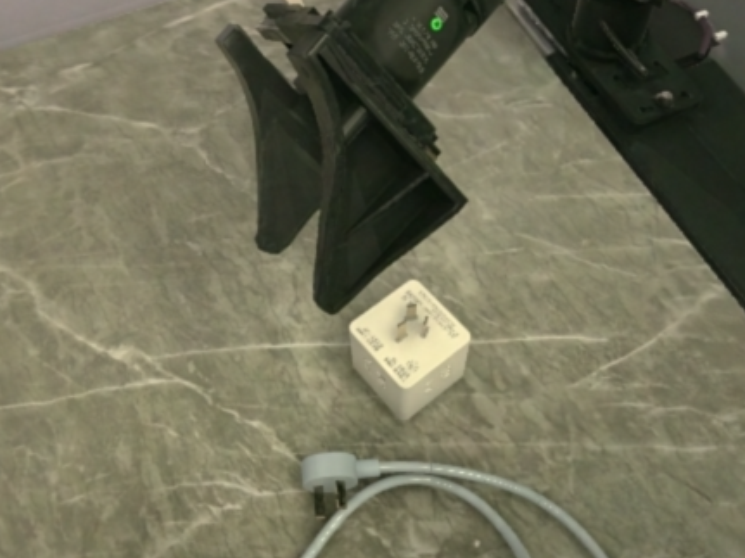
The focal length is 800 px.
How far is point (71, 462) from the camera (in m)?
0.547
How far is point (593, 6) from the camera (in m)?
0.661
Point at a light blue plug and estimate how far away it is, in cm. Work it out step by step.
Pixel: (320, 477)
Opposite edges: (307, 490), (378, 463)
Apparent size = sqrt((378 - 307)^2 + (490 - 463)^2) = 76 px
Actual size ≈ 5.0 cm
Distance = focal length * actual size / apparent size = 800 * 5.0 / 76 = 52.6 cm
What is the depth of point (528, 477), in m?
0.525
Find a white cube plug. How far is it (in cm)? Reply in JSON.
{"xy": [407, 360], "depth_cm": 51.2}
